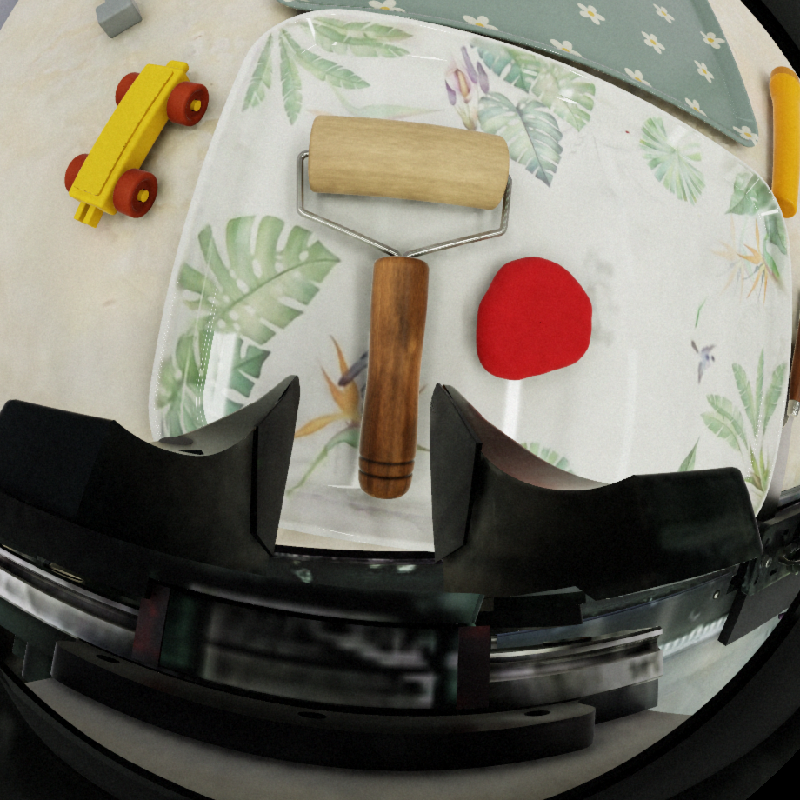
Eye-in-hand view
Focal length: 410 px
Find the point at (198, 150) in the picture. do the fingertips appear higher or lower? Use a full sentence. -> In the picture, the fingertips appear lower than the point at (198, 150).
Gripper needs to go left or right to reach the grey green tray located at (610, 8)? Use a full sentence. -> With the gripper as reference, the grey green tray located at (610, 8) sits to the right.
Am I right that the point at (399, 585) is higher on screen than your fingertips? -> No.
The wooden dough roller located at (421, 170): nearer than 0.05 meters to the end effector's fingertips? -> No
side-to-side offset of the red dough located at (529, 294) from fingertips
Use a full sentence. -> The left-right offset of the red dough located at (529, 294) with respect to the end effector is 7.5 centimeters right.
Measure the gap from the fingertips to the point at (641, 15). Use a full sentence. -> The gap between the jaw tips and the point at (641, 15) is about 42.4 centimeters.
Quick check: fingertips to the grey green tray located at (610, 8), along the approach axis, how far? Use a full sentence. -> The forward distance from the fingertips along the tool axis to the grey green tray located at (610, 8) is 31.5 centimeters.
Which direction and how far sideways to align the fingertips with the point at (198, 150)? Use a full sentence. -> For the fingers to line up with the point at (198, 150), the hand should shift 11.6 centimeters left.
